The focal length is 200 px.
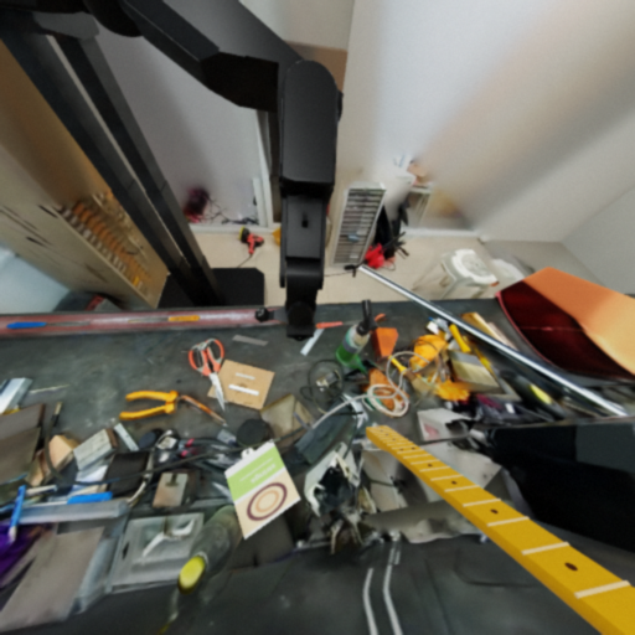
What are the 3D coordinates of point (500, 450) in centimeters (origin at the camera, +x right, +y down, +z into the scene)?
(45.1, 32.9, 50.1)

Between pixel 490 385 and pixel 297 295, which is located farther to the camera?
pixel 490 385

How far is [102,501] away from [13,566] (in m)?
0.099

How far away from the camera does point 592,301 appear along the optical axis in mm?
822

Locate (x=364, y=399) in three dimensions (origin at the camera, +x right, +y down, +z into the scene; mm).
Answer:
(122, 217, 534)

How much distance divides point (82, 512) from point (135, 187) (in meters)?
0.848

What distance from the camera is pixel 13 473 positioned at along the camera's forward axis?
1.261 ft

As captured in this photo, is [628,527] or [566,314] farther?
[566,314]

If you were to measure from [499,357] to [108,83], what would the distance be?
1.260m

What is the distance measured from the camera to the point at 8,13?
0.364m

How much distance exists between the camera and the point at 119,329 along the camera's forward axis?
22.56 inches

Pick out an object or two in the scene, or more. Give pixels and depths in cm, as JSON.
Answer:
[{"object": "long aluminium rail", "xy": [574, 390], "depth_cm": 57.9}, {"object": "small drawer rack", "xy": [356, 220], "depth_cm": 146.4}, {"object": "tan rectangular board", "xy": [236, 367], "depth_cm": 56.9}]

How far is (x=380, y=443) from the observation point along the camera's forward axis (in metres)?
0.436

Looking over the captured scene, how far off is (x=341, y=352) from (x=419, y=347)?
26.0 centimetres

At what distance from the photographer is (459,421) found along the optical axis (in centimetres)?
53.2

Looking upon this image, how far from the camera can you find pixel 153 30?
30.3 centimetres

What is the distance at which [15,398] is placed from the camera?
473mm

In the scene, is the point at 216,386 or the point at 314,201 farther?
the point at 216,386
